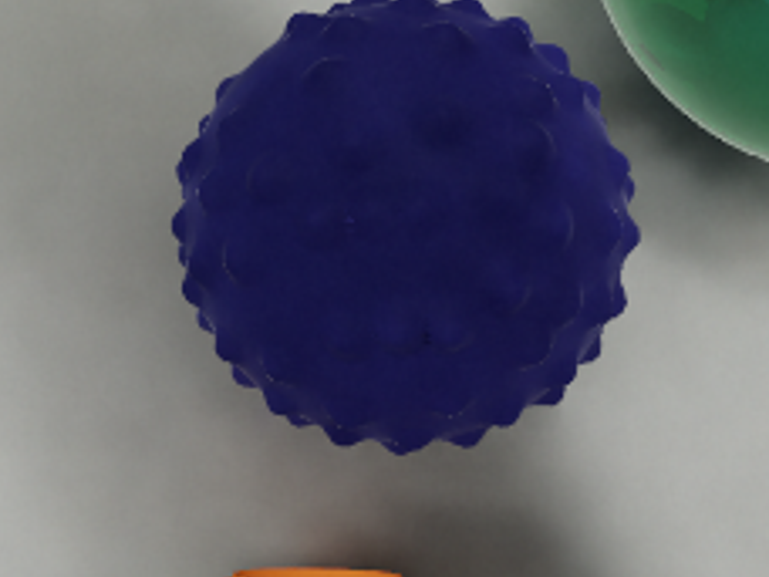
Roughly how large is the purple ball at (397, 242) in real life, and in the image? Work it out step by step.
Real size: about 7.5 cm
Edges: (300, 427), (516, 17)
Apparent size = sqrt((516 - 300)^2 + (427 - 17)^2) = 463 px
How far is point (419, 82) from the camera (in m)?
0.09
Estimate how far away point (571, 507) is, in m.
0.15
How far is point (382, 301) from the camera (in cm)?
8.4
